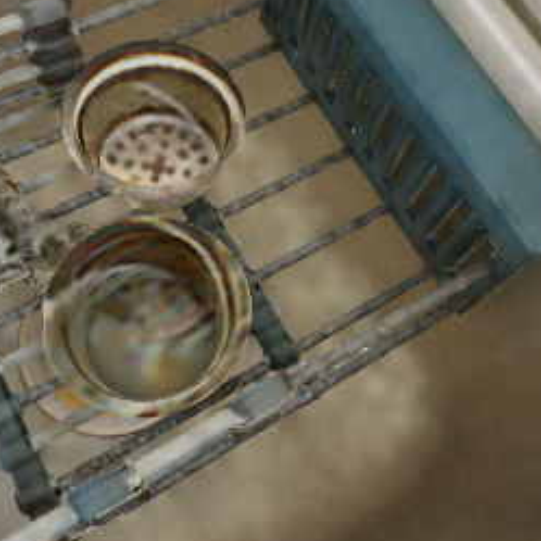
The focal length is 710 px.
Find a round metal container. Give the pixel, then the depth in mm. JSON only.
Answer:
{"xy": [157, 290], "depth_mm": 322}

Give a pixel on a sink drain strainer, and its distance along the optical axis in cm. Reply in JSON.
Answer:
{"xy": [101, 142], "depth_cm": 33.8}

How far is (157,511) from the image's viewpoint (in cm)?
39.7

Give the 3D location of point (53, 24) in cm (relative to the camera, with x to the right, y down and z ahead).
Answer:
(-9.2, -10.4, 29.7)

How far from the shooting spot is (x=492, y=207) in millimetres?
275

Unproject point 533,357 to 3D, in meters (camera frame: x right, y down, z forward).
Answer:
(0.117, 0.038, 0.316)

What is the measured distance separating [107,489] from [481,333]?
8.03 inches

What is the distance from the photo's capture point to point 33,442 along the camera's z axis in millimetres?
295

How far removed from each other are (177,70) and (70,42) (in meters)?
0.048

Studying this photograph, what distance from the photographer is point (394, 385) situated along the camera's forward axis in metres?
0.425

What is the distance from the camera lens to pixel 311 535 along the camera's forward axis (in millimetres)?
388

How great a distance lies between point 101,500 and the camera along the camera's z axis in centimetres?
22.9

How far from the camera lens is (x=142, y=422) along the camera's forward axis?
413 millimetres

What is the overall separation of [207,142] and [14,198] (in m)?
0.094

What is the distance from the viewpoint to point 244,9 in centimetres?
35.8
